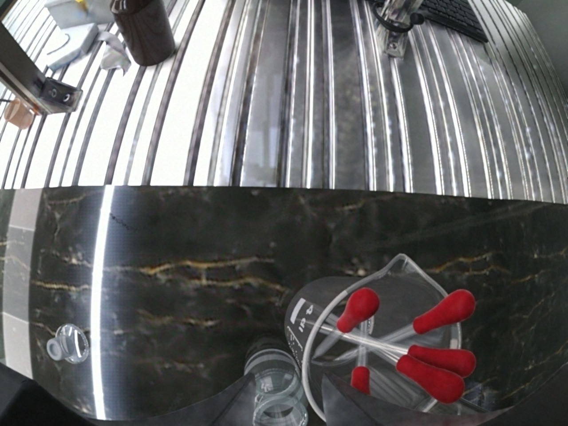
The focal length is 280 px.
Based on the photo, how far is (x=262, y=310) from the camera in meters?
0.21

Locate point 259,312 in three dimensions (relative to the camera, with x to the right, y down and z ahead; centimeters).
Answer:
(-2.0, 7.9, 21.4)

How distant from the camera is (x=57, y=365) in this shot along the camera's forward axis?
178mm

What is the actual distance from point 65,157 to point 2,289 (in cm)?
16.3

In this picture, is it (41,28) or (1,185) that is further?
(41,28)

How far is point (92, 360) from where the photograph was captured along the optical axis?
186 mm

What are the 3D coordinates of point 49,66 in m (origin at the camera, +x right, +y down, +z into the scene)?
(-0.287, -0.179, 0.225)

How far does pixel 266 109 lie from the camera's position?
251 mm

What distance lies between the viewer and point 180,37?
262 millimetres

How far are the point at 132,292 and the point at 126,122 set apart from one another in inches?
6.65

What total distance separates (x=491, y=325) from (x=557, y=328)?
0.559 feet

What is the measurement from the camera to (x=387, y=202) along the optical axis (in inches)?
9.61

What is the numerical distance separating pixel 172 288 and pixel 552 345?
0.49 m

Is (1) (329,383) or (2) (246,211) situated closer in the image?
(1) (329,383)

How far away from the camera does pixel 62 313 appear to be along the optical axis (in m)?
0.19

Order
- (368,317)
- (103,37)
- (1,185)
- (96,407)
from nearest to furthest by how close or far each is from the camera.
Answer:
(368,317) < (96,407) < (1,185) < (103,37)

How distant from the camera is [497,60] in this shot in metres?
0.32
